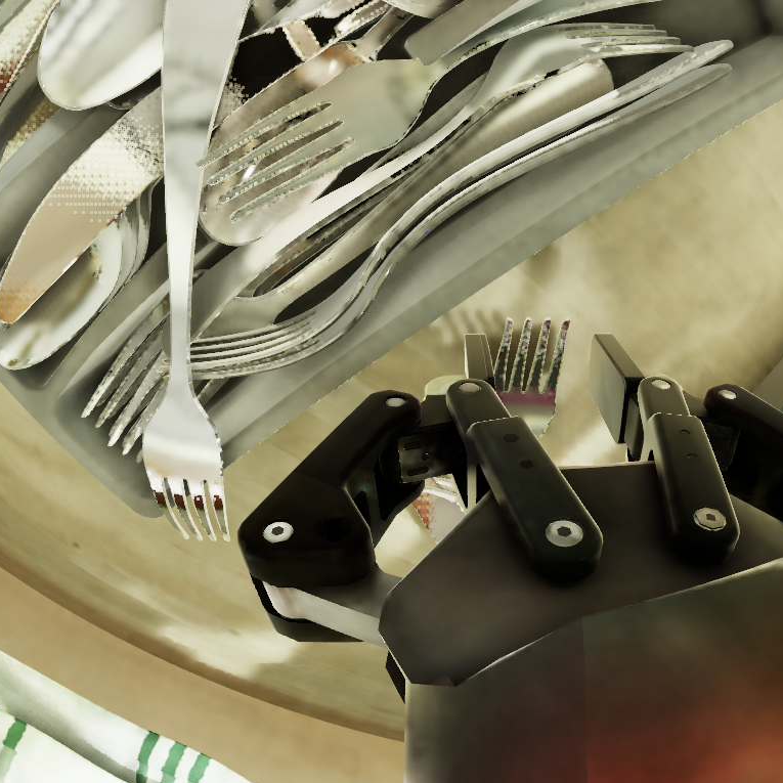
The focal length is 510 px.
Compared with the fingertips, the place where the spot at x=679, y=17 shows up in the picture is higher.
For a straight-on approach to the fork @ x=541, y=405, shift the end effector 0.6 cm right and 2.6 cm down.
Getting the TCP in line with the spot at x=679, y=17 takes 4.9 cm right and 12.3 cm up.
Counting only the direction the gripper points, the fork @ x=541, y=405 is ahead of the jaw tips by 1.2 cm.
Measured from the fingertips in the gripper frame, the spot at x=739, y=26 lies 7.4 cm right, 12.6 cm up and 1.9 cm forward.
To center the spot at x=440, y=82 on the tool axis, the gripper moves 3.3 cm left and 9.1 cm up.
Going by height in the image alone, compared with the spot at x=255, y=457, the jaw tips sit higher.
